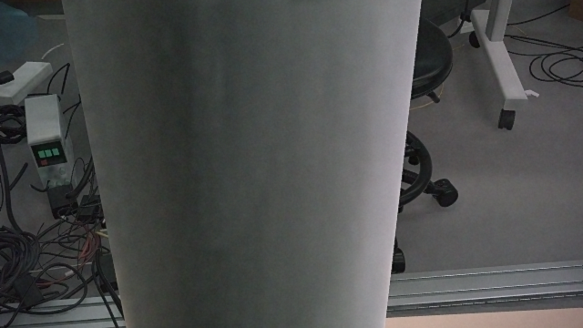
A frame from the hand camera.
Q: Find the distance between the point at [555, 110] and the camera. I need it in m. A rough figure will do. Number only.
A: 1.7
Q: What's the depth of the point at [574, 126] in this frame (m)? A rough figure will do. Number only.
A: 1.7
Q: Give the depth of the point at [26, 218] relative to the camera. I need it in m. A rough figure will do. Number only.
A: 1.4
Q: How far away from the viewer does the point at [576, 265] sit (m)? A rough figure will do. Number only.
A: 1.3
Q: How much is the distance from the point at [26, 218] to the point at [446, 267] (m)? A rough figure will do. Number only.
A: 1.0
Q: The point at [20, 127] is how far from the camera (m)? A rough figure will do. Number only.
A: 1.6
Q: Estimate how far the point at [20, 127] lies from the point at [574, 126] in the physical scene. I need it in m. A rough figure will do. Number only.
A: 1.5
